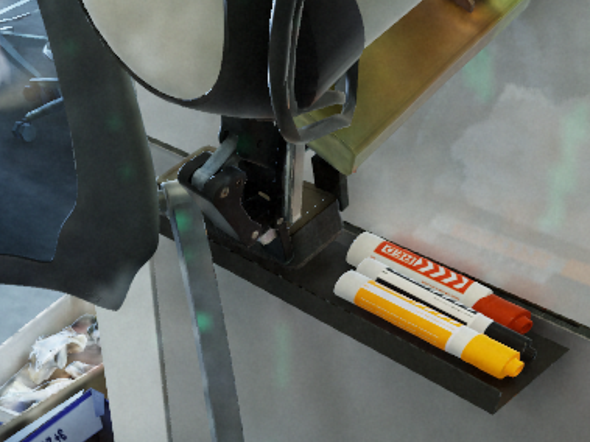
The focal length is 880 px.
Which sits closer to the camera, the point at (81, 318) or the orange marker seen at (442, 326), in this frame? The orange marker seen at (442, 326) sits closer.
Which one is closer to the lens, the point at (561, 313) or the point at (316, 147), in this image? Closer: the point at (316, 147)
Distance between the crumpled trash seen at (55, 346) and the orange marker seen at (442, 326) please Looks like 135.2 centimeters.
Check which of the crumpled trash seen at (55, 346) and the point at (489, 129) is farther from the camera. The crumpled trash seen at (55, 346) is the more distant one.
